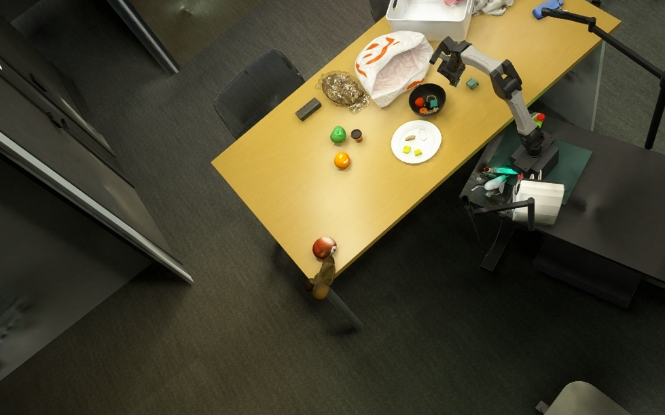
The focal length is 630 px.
How far does the brown toy seen at (324, 274) lie from the point of view of this shot?
Its depth is about 2.64 meters.
Tell me the distance from the viewpoint to the point at (526, 198).
Close to 2.55 meters.
If I'm looking through this camera, how far away is the point at (424, 184)?
Looks like 2.75 meters.
What is the depth value of the white bag seen at (398, 52)?
2.96 meters, roughly.
How far is the white plate seen at (431, 133) located from the brown toy seen at (324, 274)?
Looks like 0.81 meters.
depth of the white plate seen at (431, 133)
2.85 meters, roughly.
How far into the scene is the light grey cloth seen at (492, 5), counting from the camera?
The camera is 3.03 meters from the light grey cloth seen at (492, 5).
Camera distance of the point at (476, 5)?
The depth is 3.08 meters.
